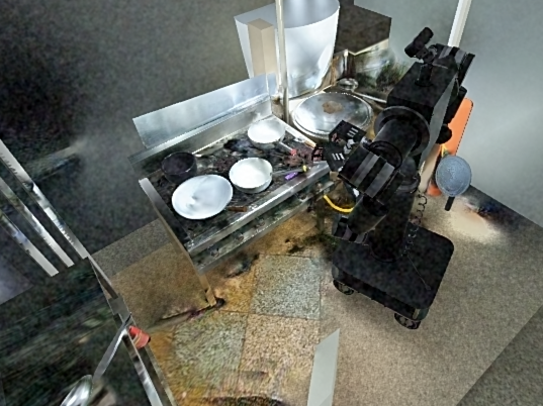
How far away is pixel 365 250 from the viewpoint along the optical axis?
2210 millimetres

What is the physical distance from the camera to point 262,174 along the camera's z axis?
2186 mm

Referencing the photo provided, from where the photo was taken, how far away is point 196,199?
2.08 meters

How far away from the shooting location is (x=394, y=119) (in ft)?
4.35

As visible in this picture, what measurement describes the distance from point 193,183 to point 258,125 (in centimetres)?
63.5

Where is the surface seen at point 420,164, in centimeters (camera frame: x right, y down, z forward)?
(61.5, -16.1, 149.0)

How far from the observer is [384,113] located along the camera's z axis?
134.8cm

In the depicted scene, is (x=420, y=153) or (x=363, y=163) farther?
(x=420, y=153)

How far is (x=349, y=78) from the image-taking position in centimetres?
278.6

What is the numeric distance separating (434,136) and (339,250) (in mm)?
940

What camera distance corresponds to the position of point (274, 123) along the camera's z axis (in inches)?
95.25

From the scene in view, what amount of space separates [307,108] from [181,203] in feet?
3.78

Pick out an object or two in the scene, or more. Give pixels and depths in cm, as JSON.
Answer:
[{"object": "white pan", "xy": [201, 202], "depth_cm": 206.9}, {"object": "round metal lid", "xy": [323, 120], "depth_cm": 245.5}]

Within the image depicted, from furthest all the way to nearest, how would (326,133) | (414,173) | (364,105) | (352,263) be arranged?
(364,105) → (326,133) → (352,263) → (414,173)

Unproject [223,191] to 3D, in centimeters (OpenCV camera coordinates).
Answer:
(-26.6, -6.6, 205.3)

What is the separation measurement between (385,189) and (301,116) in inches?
57.96

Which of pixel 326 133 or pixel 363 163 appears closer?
pixel 363 163

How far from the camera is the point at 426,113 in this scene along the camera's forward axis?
1291mm
